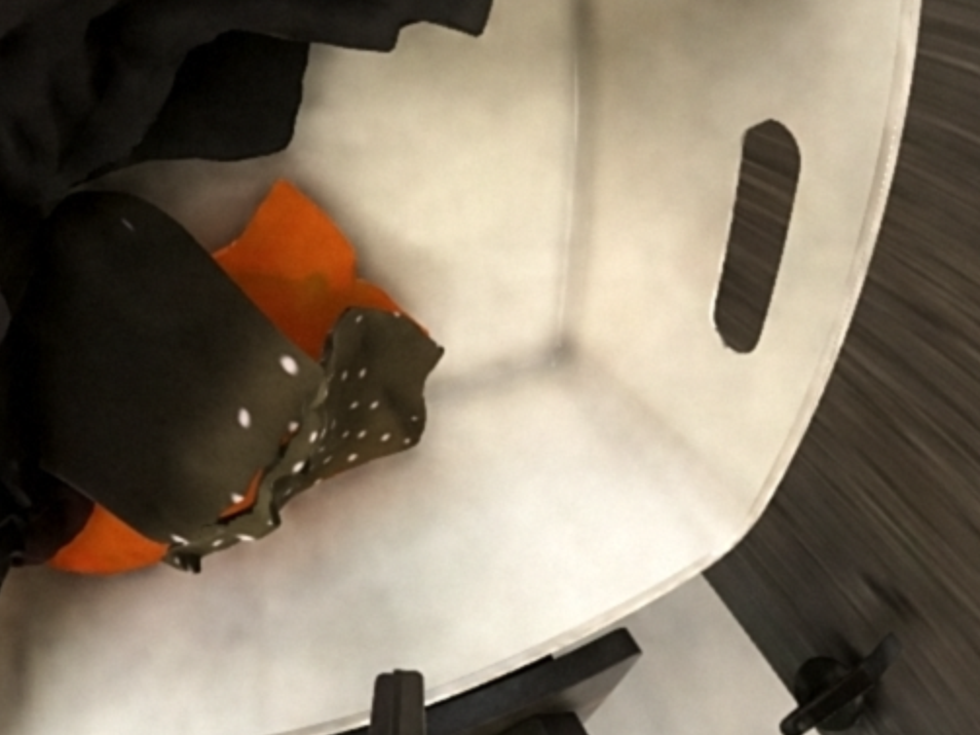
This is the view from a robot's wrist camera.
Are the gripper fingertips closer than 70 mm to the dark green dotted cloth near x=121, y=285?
no

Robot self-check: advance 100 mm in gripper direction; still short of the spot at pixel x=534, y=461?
yes

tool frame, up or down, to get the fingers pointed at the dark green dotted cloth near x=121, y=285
Move the gripper up.

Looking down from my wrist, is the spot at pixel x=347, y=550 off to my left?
yes

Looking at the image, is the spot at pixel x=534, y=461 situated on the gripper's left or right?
It's right for the spot at pixel x=534, y=461.

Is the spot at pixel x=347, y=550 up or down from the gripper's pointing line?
The gripper should go down.

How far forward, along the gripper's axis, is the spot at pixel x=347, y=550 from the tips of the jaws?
Around 136 mm forward.

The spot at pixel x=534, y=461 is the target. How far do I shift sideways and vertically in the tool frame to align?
It's 66 mm right and 16 mm down.

